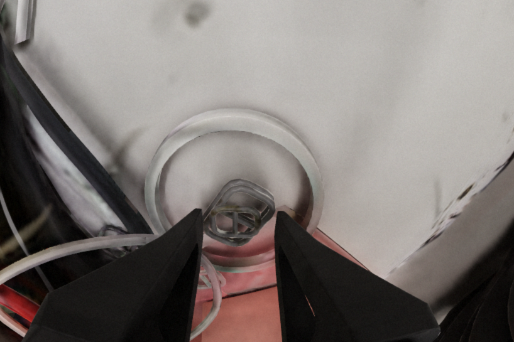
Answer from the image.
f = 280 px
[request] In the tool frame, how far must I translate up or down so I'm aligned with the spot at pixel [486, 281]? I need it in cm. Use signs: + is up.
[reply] -14.0
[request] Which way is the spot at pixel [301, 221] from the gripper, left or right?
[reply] right
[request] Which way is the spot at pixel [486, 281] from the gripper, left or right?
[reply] right
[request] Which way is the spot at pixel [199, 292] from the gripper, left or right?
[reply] left
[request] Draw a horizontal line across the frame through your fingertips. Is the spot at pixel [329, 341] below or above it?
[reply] below
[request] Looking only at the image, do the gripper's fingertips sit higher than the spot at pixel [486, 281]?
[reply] yes
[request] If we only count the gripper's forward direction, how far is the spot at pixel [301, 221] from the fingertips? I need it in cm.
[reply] 1.3
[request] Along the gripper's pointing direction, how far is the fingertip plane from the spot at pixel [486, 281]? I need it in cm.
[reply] 2.7
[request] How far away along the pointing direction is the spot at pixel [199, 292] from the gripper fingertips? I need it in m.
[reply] 0.025
